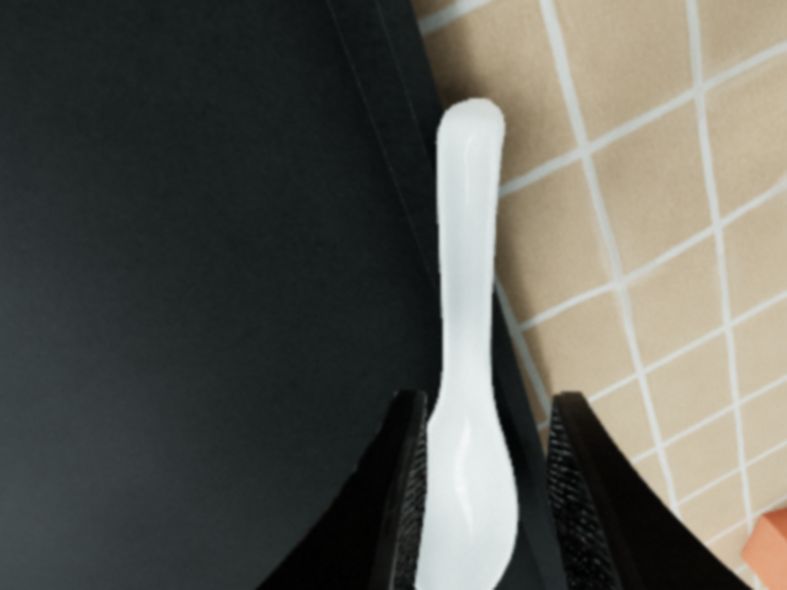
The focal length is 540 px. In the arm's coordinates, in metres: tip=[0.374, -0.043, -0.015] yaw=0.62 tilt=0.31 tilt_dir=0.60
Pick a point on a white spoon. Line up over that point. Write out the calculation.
White spoon: pixel (467, 209)
Where the gripper would land: (448, 341)
Gap right in the picture: about 0.003 m
Gap up in the picture: about 0.039 m
Picture right, in the arm's axes = (cos(yaw), sin(yaw)) = (cos(0.62), sin(0.62)) = (0.814, 0.581)
Picture up, in the arm's axes = (-sin(yaw), cos(yaw)) = (-0.581, 0.814)
Move = gap right * picture right + gap up * picture up = 0.003 * (0.814, 0.581) + 0.039 * (-0.581, 0.814) = (-0.020, 0.033) m
New position = tip + move = (0.374, -0.043) + (-0.020, 0.033) = (0.354, -0.010) m
Distance to move = sqrt((-0.020)^2 + 0.033^2) = 0.039 m
Lined up already (within 0.02 m)? 0.039 >= 0.02, so no
